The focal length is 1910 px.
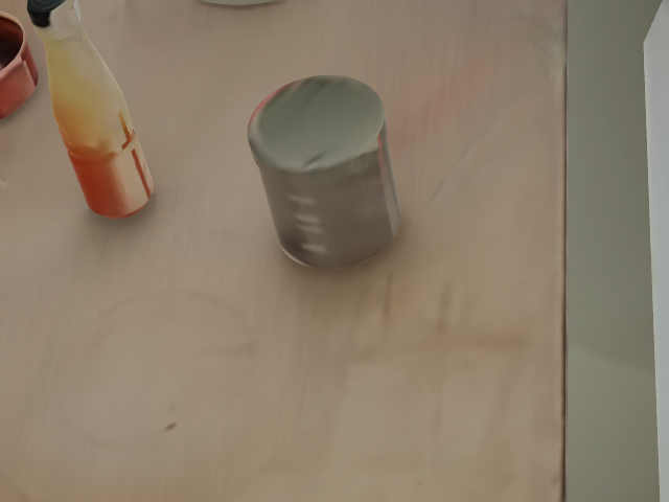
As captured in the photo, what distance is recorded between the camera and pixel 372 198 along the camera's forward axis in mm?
1395

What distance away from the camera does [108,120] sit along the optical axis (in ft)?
4.724

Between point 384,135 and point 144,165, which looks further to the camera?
point 144,165

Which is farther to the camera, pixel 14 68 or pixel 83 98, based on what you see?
pixel 14 68

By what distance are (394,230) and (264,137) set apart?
128mm

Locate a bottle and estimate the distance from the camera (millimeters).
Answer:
[94, 122], 1436 millimeters

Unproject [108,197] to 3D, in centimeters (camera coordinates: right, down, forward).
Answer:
(-17.7, -4.2, 149.0)

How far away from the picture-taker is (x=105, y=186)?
1.481 meters

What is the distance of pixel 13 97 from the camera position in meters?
1.622

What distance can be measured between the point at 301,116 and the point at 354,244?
0.103 metres

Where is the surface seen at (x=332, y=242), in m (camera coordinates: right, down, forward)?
(-0.001, -0.007, 1.409)

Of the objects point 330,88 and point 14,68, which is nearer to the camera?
point 330,88

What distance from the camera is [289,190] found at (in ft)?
4.523

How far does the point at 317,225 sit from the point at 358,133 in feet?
0.250

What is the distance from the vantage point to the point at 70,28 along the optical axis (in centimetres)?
138.6

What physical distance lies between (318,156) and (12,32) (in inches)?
16.79

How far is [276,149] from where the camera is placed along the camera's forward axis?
1.377 m

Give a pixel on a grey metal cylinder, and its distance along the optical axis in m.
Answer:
(298, 150), 1.372 m

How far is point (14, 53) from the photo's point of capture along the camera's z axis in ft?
5.454
